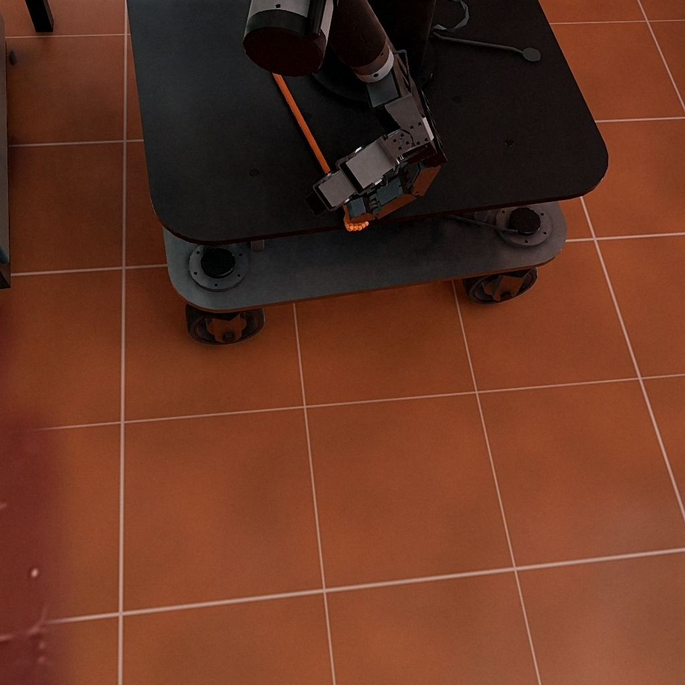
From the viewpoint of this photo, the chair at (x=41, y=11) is 159.2 cm away.
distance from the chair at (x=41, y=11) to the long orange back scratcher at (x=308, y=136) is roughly 90.8 cm
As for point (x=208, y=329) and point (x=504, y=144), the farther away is point (x=208, y=329).
